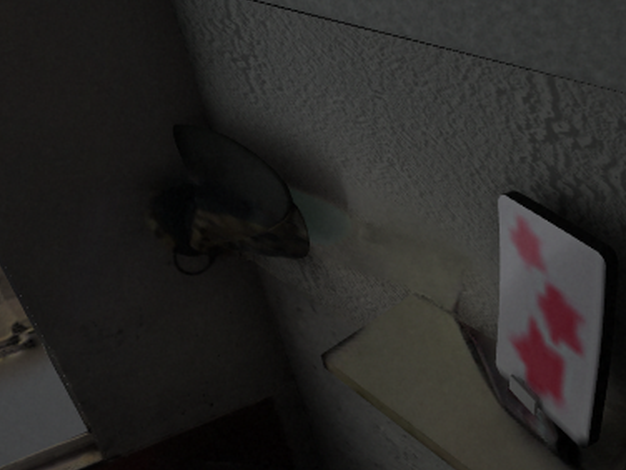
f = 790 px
(1) For my depth test, please say which of pixel [585, 242] and the phone at [535, 312] is the farther object.
Solution: the phone at [535, 312]
(2) Let me know whether the wall shelf at [465, 412] is farther from the camera than 80 centimetres.
Solution: no
(3) Need depth of pixel [503, 389] from the camera.
Solution: 59.7 centimetres
(4) What's the camera's distance to pixel [600, 247]?
Solution: 43.8 centimetres
(5) Does the gap between the lens and pixel [545, 324] exceed 100 centimetres?
Solution: no
(6) What's the 3D distance pixel [545, 324] to the wall shelf at [465, 412]?
Solution: 11.0 centimetres
(7) I'd like the distance from the camera to pixel [556, 420].
Solution: 53.6 centimetres
